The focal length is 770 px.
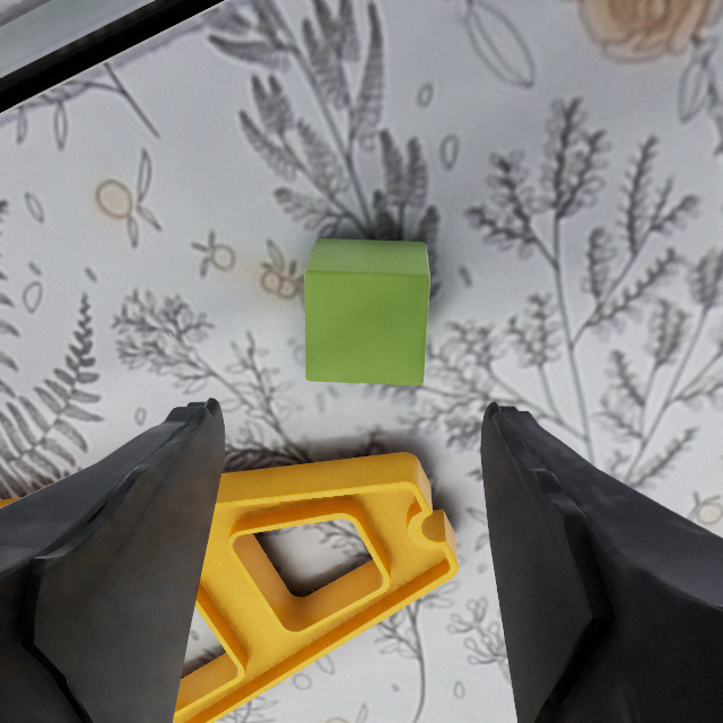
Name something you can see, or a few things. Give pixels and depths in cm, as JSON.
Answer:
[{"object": "green block", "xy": [369, 330], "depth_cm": 16.3}]

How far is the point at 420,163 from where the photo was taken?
0.172 metres

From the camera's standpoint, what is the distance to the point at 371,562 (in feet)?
0.712

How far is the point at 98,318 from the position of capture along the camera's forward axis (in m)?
0.192

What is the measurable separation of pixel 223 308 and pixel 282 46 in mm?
62

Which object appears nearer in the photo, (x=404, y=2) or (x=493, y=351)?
(x=404, y=2)

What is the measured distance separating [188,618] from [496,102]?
12.0 centimetres

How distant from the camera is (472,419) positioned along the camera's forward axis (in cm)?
20.0

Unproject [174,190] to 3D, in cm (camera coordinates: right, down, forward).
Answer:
(-4.3, -3.9, 17.7)

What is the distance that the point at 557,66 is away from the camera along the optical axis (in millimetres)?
163

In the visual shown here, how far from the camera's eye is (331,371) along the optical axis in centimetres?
16.7

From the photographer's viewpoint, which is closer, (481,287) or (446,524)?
(481,287)

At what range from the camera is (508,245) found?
0.180 metres

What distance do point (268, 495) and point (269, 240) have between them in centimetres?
6.3

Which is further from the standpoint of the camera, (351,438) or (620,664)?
(351,438)

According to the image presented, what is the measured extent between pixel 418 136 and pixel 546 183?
0.100 ft

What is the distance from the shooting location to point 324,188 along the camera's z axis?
17.6 centimetres

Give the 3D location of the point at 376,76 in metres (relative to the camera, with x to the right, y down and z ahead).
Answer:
(0.003, -0.061, 0.165)
